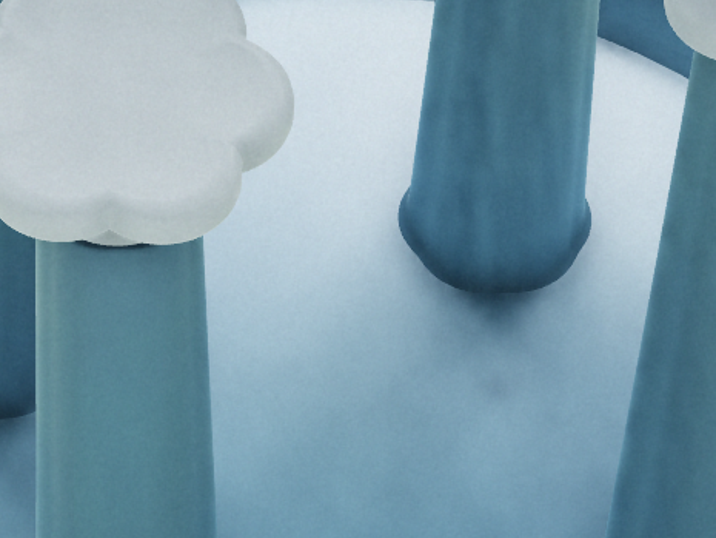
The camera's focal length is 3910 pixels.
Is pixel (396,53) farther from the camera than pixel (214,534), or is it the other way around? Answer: That would be pixel (396,53).
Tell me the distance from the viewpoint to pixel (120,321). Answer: Maybe 38.1 cm.
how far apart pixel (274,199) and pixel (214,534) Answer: I get 11.0 cm.
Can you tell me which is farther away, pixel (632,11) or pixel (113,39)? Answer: I'd go with pixel (632,11).
